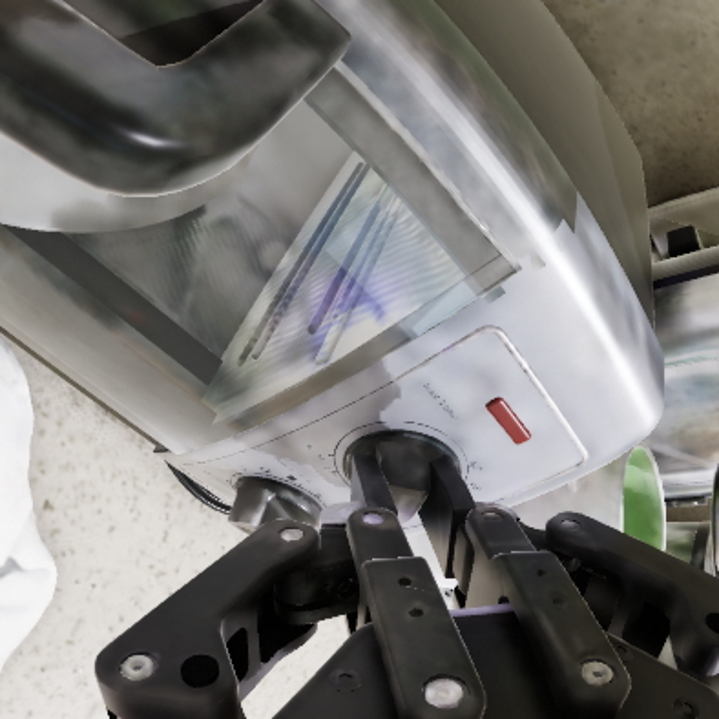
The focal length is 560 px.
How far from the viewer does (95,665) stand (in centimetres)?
7.0

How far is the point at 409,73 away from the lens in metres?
0.105

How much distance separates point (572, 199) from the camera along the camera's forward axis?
13.6cm

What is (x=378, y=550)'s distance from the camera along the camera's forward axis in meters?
0.108

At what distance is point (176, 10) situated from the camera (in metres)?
0.088

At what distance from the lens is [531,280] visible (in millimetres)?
131

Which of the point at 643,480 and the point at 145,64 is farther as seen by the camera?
the point at 643,480

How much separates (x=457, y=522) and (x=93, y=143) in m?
0.113

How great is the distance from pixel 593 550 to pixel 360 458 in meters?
0.073

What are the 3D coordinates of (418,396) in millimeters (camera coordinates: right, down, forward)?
(17, 10, 154)

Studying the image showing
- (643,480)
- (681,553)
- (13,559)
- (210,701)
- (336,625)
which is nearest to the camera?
(210,701)

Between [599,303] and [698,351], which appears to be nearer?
[599,303]

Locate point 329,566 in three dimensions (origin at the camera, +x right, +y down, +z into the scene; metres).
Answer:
(-0.006, 0.044, 0.112)

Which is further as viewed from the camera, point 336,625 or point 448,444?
point 336,625

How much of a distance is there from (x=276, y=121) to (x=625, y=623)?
0.122 m

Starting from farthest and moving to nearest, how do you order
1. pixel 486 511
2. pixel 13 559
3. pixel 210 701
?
1. pixel 13 559
2. pixel 486 511
3. pixel 210 701

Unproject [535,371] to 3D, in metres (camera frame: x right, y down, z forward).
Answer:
(0.048, 0.002, 0.146)

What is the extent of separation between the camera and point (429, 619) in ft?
0.266

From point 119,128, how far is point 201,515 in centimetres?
23.5

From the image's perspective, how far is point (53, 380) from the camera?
0.231 meters

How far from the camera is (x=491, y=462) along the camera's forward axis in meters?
0.168

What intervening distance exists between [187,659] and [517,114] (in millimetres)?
136

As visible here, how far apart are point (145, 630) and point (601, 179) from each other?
0.623 feet
